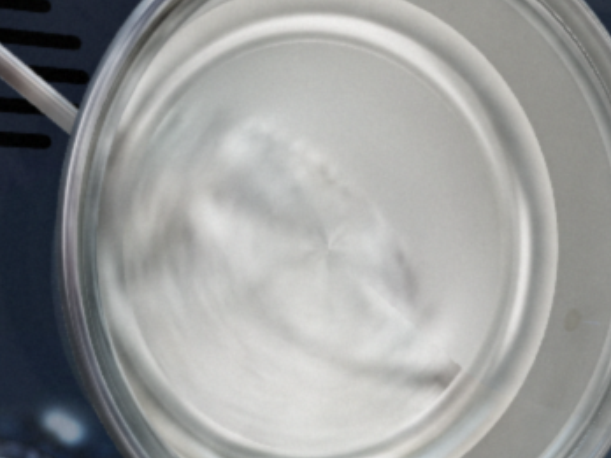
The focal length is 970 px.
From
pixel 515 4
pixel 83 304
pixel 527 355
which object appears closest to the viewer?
pixel 83 304

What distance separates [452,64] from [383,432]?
0.07 metres

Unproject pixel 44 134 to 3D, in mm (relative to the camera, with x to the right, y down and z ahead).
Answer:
(-43, -16, 166)

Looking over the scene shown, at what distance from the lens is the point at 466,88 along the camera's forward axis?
182mm

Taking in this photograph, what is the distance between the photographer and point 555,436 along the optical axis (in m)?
0.16

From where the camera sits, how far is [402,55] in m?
0.18

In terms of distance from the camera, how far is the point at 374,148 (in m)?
0.17

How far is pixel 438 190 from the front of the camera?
0.18 m

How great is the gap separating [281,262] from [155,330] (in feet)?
0.08

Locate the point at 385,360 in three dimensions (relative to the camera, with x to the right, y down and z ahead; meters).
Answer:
(0.015, 0.024, 0.175)

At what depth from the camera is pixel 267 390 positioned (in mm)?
166

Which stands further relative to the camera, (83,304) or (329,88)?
(329,88)

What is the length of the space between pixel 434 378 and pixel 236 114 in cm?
6.0

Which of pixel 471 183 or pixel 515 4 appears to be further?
pixel 471 183

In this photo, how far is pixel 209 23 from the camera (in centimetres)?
16.1

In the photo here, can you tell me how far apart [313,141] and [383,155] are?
14mm

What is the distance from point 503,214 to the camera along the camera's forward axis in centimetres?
18.6
